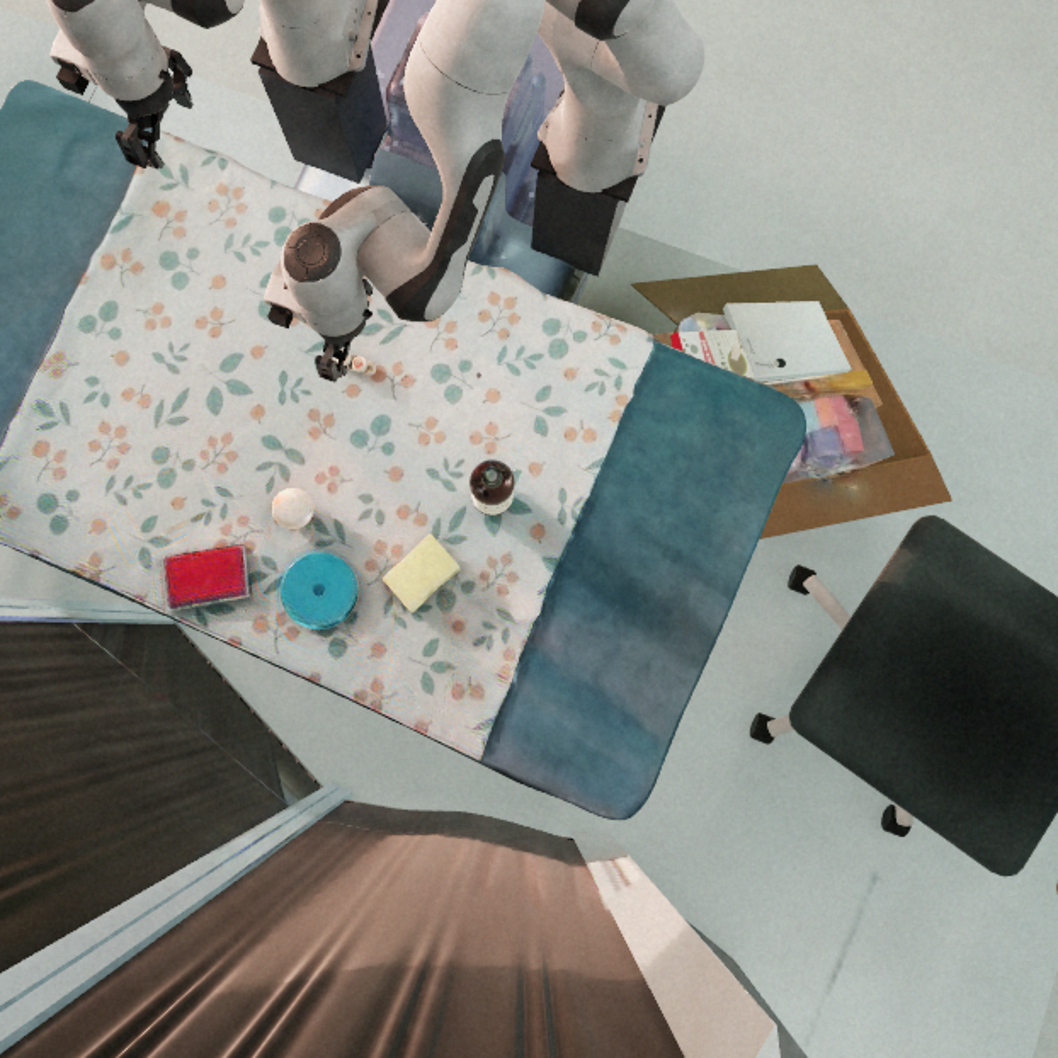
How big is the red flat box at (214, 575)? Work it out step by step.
Real size ≈ 12.5 cm
Edge pixels: (165, 584), (246, 570)
Apparent size = √((246 - 165)² + (584 - 570)²) = 82 px
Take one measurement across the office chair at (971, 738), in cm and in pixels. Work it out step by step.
Real size ≈ 47.1 cm
Edge pixels: (933, 831), (1037, 583)
Apparent size = √((1037 - 933)² + (831 - 583)²) = 269 px
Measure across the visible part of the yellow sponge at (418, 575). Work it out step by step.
Real size ≈ 10.0 cm
Edge pixels: (396, 596), (445, 551)
Apparent size = √((445 - 396)² + (596 - 551)²) = 67 px
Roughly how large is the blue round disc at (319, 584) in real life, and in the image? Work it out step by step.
Real size ≈ 11.8 cm
Edge pixels: (319, 551), (319, 629)
Apparent size = 629 - 551 = 78 px
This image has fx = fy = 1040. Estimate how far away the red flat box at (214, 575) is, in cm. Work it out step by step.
Distance from the camera = focal length × real size / apparent size = 1040 × 12.5 / 82 = 158.5 cm
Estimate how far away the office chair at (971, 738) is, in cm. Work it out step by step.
Distance from the camera = focal length × real size / apparent size = 1040 × 47.1 / 269 = 182.1 cm
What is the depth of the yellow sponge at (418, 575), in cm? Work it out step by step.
Distance from the camera = focal length × real size / apparent size = 1040 × 10.0 / 67 = 155.2 cm
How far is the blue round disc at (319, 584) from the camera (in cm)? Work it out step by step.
Distance from the camera = focal length × real size / apparent size = 1040 × 11.8 / 78 = 157.3 cm
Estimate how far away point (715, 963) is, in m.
0.69
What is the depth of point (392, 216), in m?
1.25
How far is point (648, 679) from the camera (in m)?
1.58
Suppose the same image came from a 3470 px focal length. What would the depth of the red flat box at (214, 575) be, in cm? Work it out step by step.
Distance from the camera = focal length × real size / apparent size = 3470 × 12.5 / 82 = 529.0 cm
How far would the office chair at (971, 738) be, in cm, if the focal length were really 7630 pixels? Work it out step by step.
Distance from the camera = focal length × real size / apparent size = 7630 × 47.1 / 269 = 1336.0 cm
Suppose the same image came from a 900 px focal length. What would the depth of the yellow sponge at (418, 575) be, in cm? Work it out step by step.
Distance from the camera = focal length × real size / apparent size = 900 × 10.0 / 67 = 134.3 cm
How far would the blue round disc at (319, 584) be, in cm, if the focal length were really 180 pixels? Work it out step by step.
Distance from the camera = focal length × real size / apparent size = 180 × 11.8 / 78 = 27.2 cm
